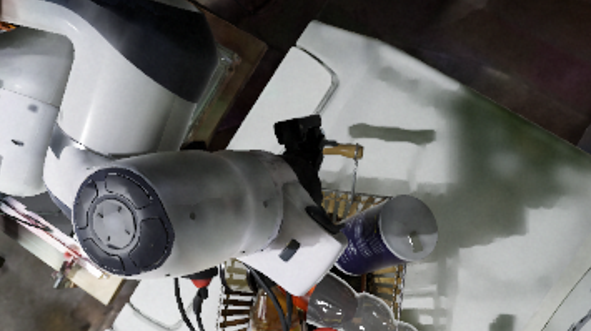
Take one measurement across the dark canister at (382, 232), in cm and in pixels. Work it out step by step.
Real size ≈ 8.0 cm
Edges: (376, 204), (391, 265)
Size in pixels = √((391 − 376)² + (265 − 204)²) = 63 px
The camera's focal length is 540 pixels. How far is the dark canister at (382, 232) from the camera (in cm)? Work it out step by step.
Depth = focal length × real size / size in pixels = 540 × 8.0 / 63 = 68.6 cm
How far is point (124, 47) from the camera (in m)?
0.349
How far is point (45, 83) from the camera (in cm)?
66.8
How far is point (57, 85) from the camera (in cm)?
67.6
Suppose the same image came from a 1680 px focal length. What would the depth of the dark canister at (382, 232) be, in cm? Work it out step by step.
Depth = focal length × real size / size in pixels = 1680 × 8.0 / 63 = 213.3 cm
